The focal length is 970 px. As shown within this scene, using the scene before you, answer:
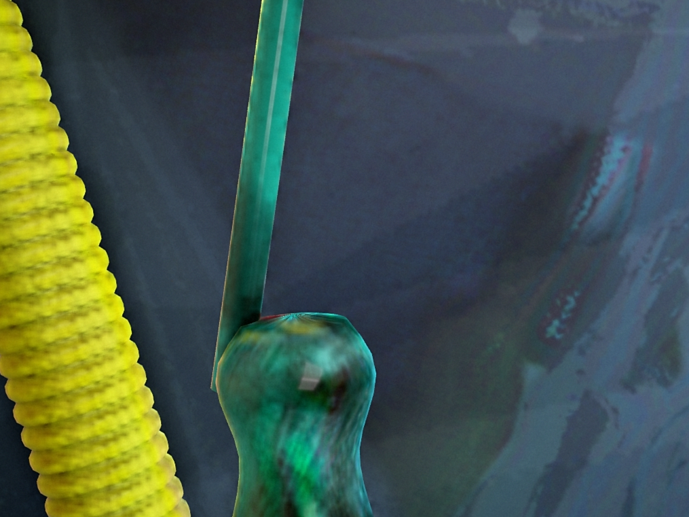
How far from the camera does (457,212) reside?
0.622 ft

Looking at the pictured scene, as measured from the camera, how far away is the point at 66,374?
0.553ft

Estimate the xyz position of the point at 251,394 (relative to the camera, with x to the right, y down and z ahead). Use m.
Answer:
(-0.010, 0.015, 0.107)

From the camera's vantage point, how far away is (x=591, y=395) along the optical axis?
0.639 feet

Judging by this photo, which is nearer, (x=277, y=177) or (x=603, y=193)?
(x=277, y=177)

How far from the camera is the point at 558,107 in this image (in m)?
0.19

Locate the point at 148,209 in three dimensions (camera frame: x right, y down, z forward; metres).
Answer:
(-0.038, -0.010, 0.191)

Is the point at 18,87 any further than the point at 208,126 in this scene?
No

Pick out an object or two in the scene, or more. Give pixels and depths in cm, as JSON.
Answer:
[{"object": "green screwdriver", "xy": [285, 435], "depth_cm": 10.8}]

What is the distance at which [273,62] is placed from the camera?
110mm

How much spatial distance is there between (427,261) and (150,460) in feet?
0.21

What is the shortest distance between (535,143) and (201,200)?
6.6 centimetres

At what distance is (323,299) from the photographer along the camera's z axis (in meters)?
0.19

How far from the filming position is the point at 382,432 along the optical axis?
197mm

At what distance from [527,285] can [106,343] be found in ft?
0.27

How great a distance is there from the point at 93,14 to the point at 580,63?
9.3 centimetres

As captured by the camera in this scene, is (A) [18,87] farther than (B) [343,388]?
Yes

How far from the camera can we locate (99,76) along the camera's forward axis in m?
0.19
